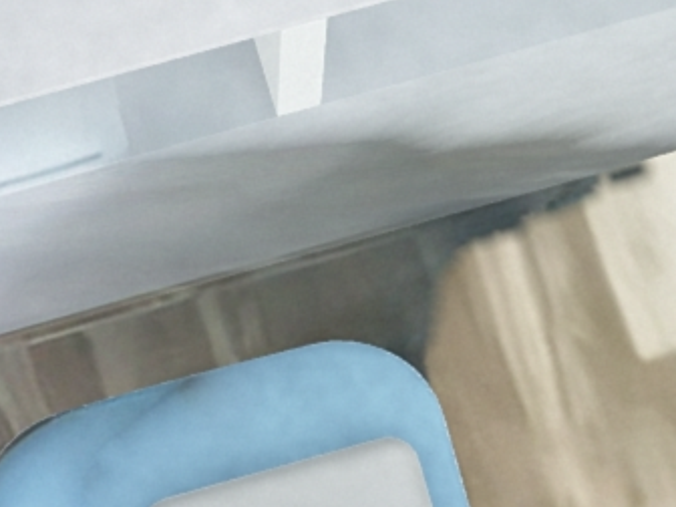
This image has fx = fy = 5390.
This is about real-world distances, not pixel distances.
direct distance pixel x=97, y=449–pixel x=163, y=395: 0.07m.
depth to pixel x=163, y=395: 4.41m.
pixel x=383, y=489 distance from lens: 4.31m.
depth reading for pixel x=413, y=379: 4.39m.
